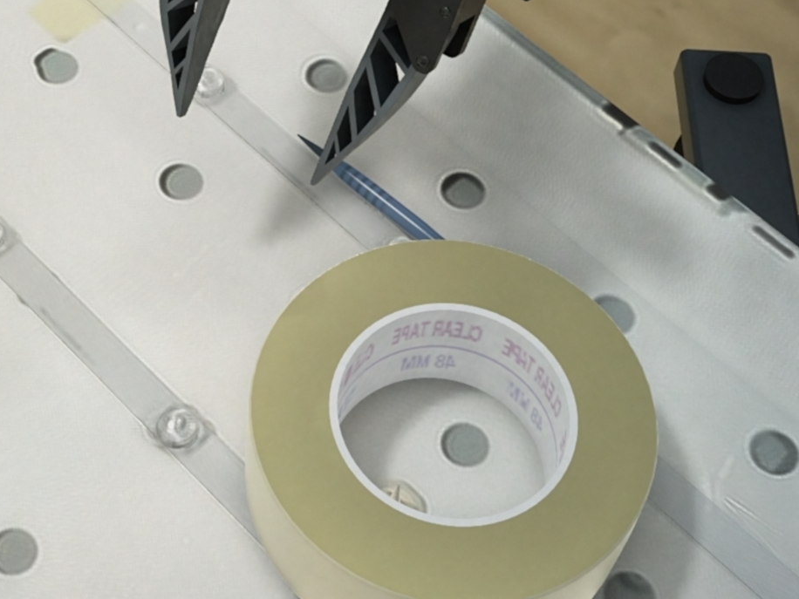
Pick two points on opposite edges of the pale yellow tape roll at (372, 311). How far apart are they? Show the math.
Physical size ≈ 13.4 cm
Opposite edges: (247, 419), (656, 419)
Apparent size = 656 - 247 = 409 px
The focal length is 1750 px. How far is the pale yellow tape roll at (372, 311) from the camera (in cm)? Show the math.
Distance = focal length · physical size / apparent size = 1750 · 13.4 / 409 = 57.3 cm
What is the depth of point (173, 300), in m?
0.648
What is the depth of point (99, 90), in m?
0.703
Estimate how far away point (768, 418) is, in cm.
62.6
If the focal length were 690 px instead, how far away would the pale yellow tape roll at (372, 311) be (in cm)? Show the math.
Distance = focal length · physical size / apparent size = 690 · 13.4 / 409 = 22.6 cm
